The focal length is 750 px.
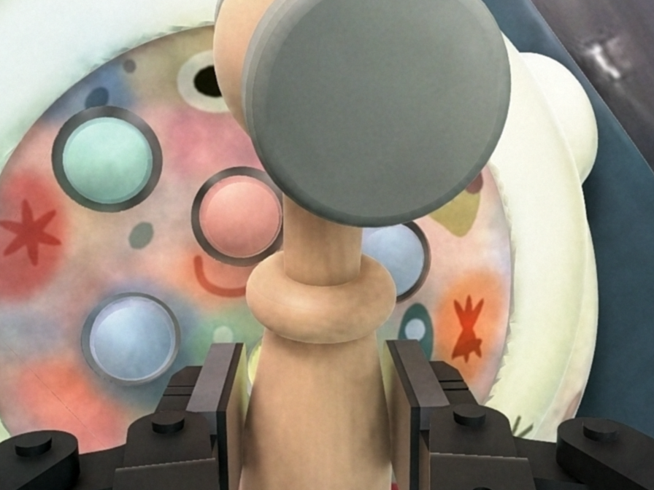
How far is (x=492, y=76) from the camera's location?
0.296 feet

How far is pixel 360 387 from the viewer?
0.449 ft

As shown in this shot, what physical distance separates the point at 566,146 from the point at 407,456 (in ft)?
0.422

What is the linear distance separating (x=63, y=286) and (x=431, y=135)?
0.402 ft

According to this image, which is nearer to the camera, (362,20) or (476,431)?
(362,20)

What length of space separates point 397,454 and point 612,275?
16.7 cm

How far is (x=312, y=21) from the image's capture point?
3.29 inches

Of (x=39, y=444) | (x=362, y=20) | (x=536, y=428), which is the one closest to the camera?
(x=362, y=20)

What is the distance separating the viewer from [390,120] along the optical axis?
0.295ft

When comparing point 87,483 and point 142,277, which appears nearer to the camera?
point 87,483

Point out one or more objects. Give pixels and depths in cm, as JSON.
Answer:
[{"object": "beige mallet", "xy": [333, 117], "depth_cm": 8.8}]

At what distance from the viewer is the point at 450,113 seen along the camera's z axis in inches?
3.58

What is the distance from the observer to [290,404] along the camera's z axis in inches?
5.34

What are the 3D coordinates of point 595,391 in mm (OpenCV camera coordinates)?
(101, 55, 282)

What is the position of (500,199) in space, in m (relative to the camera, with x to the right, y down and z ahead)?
(0.048, -0.013, 0.207)

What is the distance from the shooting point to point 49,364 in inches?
7.31

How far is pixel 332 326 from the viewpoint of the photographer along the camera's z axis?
126 mm

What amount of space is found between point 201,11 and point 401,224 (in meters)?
0.075
